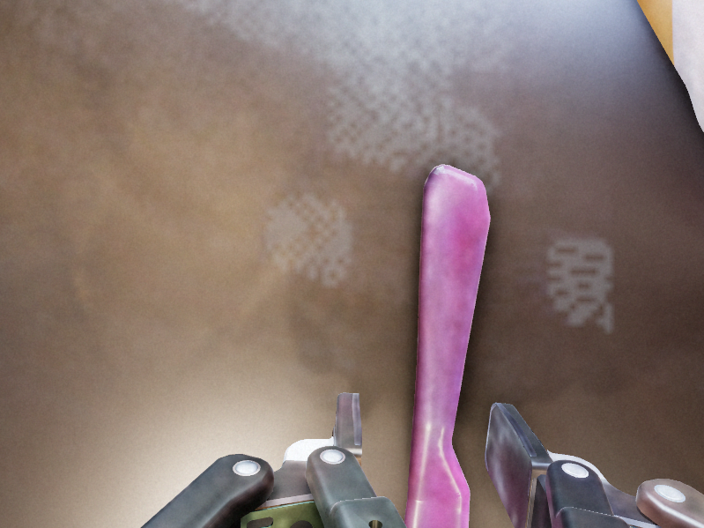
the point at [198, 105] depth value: 18.1 centimeters
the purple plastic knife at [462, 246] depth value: 17.2 centimeters
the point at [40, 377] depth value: 17.9 centimeters
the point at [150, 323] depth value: 18.0 centimeters
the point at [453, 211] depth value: 17.4 centimeters
